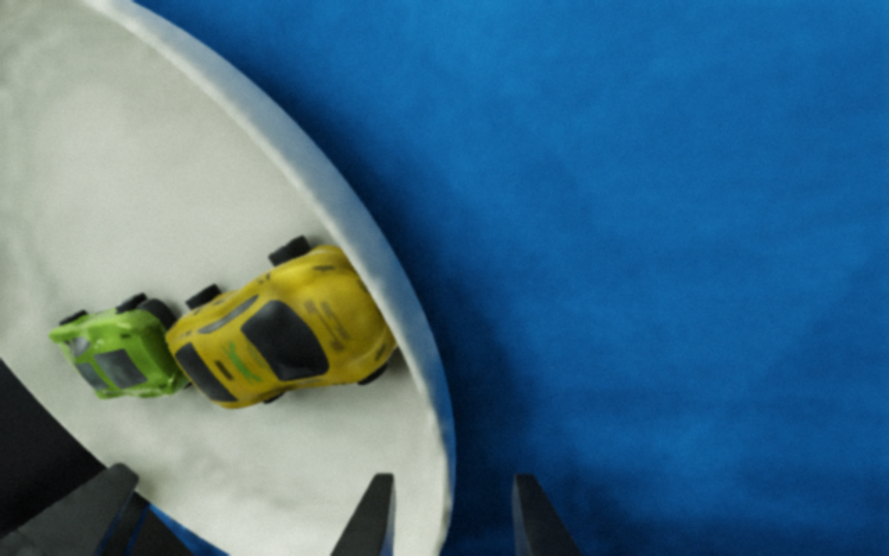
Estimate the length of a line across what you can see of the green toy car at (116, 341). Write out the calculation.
Real span ≈ 3.3 cm
Opposite edges: (107, 310), (133, 396)
Apparent span = √((133 − 107)² + (396 − 310)²) = 90 px
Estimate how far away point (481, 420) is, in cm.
12.8
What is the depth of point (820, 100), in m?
0.07
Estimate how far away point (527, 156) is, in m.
0.09
